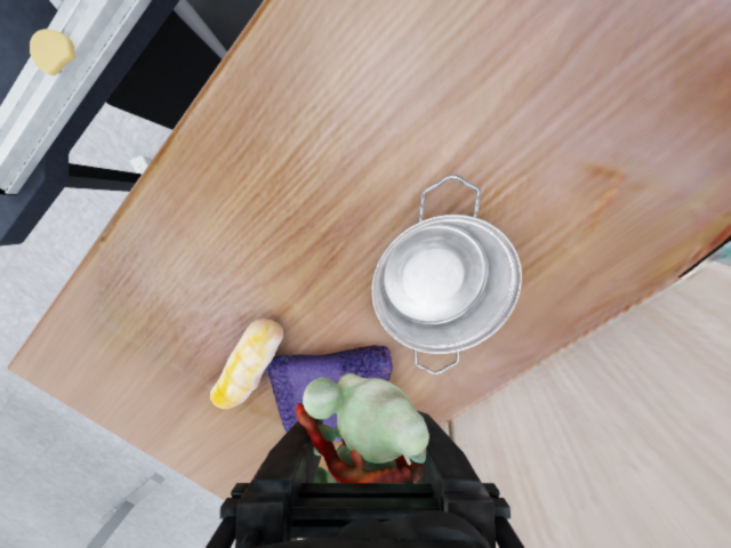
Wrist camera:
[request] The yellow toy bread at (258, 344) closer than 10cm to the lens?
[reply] no
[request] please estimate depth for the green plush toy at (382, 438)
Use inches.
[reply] 3.3in, roughly.
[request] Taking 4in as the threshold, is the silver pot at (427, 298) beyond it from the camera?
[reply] yes
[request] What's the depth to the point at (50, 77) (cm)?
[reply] I'd estimate 16.3cm.
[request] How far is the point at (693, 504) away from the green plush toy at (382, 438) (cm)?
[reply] Looks like 16.5cm.
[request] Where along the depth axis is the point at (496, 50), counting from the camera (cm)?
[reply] Its depth is about 13.3cm.
